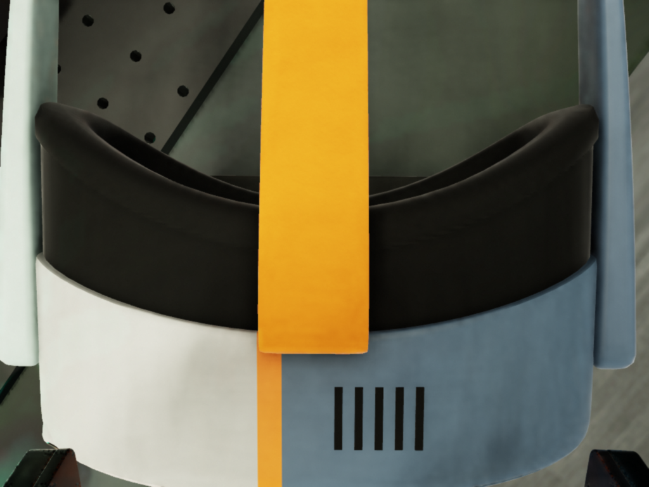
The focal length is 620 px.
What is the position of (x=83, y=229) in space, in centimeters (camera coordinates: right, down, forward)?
(-6.1, -0.4, 15.7)

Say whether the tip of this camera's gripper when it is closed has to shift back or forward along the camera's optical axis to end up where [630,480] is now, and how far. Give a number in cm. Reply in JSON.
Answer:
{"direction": "back", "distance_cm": 2.3}

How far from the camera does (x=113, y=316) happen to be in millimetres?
154

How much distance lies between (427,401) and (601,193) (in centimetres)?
7.1

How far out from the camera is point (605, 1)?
0.156 m

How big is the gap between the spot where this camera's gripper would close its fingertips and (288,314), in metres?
0.033

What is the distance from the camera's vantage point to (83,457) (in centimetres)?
16.1

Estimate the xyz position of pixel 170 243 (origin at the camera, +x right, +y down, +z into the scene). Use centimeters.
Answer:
(-3.8, 0.0, 15.2)

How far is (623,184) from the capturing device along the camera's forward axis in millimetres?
161

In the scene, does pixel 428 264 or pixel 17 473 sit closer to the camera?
pixel 17 473

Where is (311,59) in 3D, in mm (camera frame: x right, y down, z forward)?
(-3, -43, 146)

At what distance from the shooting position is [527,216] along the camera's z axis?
0.506ft

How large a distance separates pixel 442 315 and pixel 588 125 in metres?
0.062

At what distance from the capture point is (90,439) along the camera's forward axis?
0.159 metres

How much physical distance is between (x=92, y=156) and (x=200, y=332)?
2.01 inches

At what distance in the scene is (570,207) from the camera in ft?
0.522

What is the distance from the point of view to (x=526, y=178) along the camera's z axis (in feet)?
0.496

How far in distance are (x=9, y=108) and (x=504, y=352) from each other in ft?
0.459

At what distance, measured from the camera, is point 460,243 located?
152mm

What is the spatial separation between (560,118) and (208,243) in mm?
101

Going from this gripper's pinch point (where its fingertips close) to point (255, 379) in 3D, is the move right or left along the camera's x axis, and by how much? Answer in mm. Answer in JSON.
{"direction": "left", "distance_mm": 18}

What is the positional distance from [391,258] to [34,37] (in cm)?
10.8

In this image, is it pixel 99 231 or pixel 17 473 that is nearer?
pixel 17 473

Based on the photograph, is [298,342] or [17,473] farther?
[298,342]

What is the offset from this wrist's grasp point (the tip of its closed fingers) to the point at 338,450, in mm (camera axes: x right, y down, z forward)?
(2, 14, 38)
